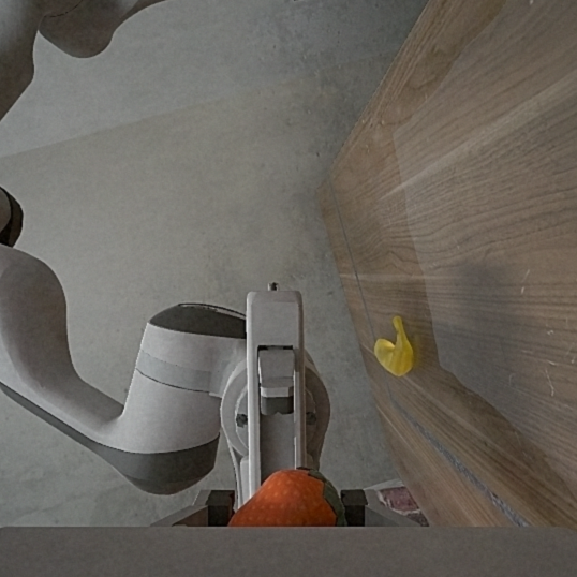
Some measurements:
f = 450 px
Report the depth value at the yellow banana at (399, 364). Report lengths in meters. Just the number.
0.651

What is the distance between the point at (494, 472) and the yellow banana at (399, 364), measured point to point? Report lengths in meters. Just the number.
0.206

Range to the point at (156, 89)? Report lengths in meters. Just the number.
1.116

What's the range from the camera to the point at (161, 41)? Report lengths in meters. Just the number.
1.112

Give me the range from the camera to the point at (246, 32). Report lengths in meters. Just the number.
1.116

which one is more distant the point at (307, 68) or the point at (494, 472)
point at (307, 68)

